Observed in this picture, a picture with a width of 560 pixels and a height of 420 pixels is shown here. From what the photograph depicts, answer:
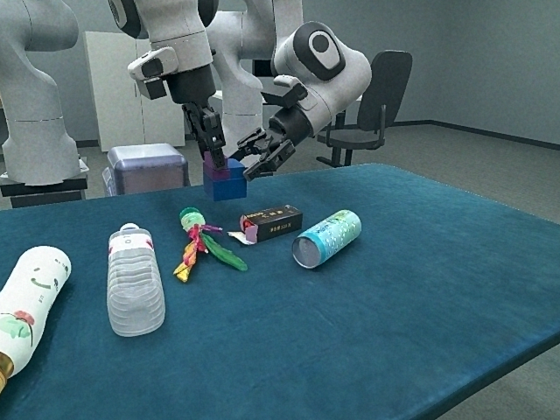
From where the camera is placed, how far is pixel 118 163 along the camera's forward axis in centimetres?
98.4

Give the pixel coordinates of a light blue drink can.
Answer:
[317,237]

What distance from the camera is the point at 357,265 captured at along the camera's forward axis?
1.957 feet

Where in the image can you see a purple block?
(225, 176)

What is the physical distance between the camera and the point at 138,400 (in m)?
0.34

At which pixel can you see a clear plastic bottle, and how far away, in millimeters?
(123, 303), 392 millimeters

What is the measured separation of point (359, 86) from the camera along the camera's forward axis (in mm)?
715

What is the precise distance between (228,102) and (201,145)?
334 mm

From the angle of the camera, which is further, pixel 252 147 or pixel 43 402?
pixel 252 147

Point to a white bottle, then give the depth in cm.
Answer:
(3, 340), 33.2 cm

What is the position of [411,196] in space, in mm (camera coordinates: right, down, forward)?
(326, -34, 918)

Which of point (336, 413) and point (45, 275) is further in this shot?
point (45, 275)

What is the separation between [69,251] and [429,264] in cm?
59.2

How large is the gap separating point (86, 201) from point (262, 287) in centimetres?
49.1

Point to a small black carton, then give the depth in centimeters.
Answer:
[293, 220], 68.5 centimeters

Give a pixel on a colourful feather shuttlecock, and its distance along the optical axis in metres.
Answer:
(187, 214), 0.660 metres

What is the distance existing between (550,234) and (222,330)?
0.69 m

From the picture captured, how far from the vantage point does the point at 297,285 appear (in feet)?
1.75

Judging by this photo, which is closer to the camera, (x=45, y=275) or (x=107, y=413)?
(x=107, y=413)

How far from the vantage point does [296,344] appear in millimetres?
425

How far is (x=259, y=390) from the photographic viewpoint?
0.36m

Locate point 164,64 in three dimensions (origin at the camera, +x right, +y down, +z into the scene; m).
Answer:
(-0.172, -0.215, 0.534)

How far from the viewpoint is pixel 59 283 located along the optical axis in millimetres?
451
